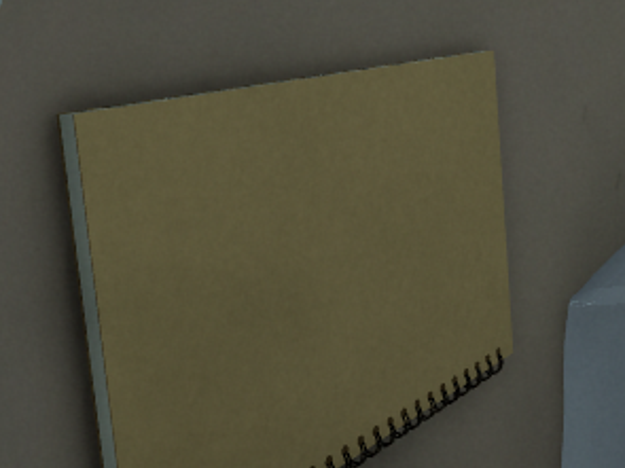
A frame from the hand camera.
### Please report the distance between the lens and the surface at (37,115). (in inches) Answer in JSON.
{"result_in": 10.8}

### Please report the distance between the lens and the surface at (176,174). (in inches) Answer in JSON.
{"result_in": 11.8}

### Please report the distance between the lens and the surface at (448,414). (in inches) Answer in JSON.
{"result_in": 17.1}

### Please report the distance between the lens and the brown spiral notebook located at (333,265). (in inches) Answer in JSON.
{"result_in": 13.9}

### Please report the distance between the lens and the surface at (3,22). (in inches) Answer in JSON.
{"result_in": 10.4}

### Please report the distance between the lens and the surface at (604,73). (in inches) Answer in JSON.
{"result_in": 20.6}

